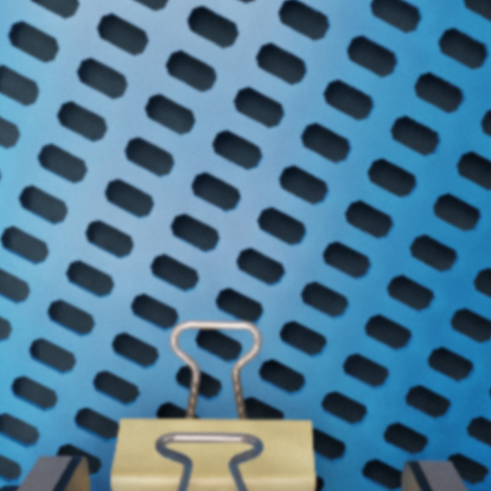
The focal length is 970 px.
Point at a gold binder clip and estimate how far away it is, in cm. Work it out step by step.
Pixel: (165, 490)
Endpoints: (119, 428), (310, 431)
Apparent size = √((310 - 119)² + (431 - 428)²) = 191 px
True size ≈ 3.2 cm
Distance from the camera = focal length × true size / apparent size = 970 × 3.2 / 191 = 16.3 cm
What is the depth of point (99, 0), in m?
0.15
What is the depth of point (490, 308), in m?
0.16
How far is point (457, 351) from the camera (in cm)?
16.1
